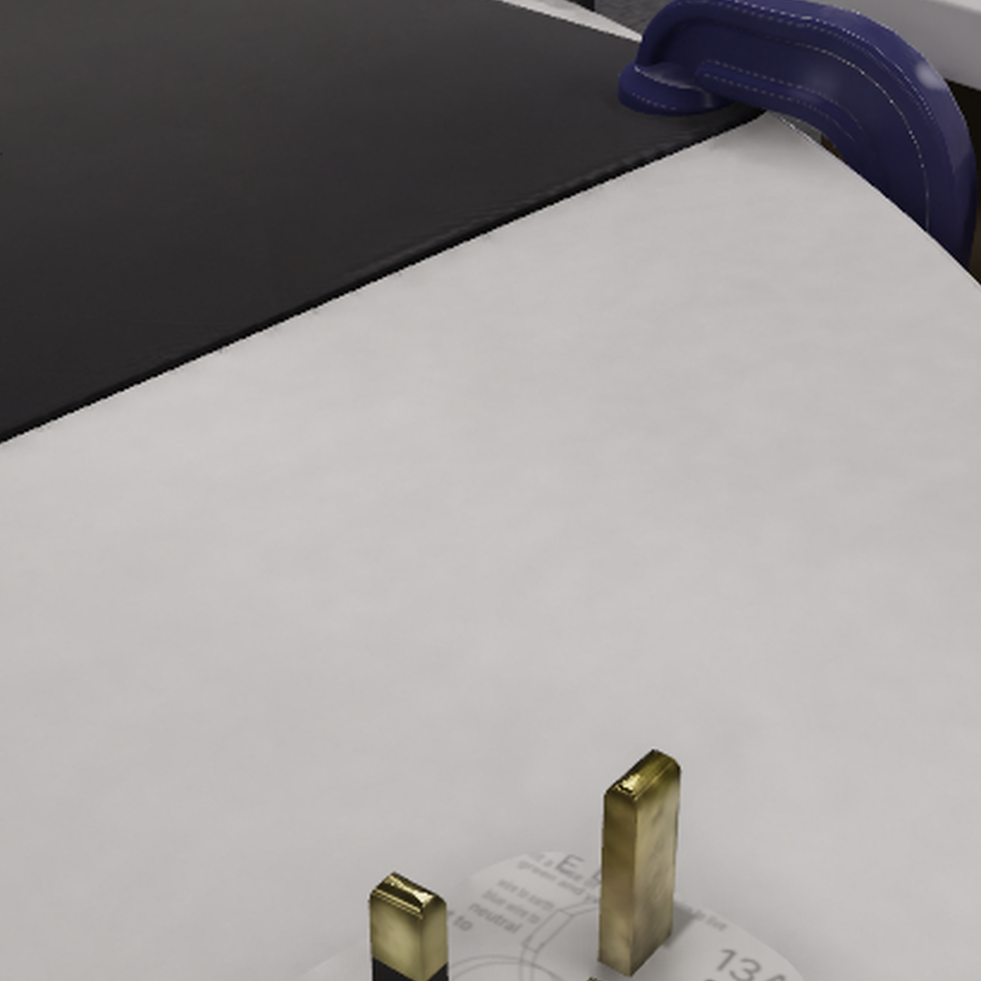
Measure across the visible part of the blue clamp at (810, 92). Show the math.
Real size ≈ 8.5 cm
Edge pixels: (654, 17), (975, 172)
Size in pixels = √((975 - 654)² + (172 - 17)²) = 356 px
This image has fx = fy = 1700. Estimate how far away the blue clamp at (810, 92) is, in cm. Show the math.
Distance from the camera = focal length × real size / size in pixels = 1700 × 8.5 / 356 = 40.6 cm
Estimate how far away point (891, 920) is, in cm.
20.0
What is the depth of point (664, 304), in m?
0.334
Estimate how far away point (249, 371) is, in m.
0.323
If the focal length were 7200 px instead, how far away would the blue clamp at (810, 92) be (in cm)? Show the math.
Distance from the camera = focal length × real size / size in pixels = 7200 × 8.5 / 356 = 171.9 cm
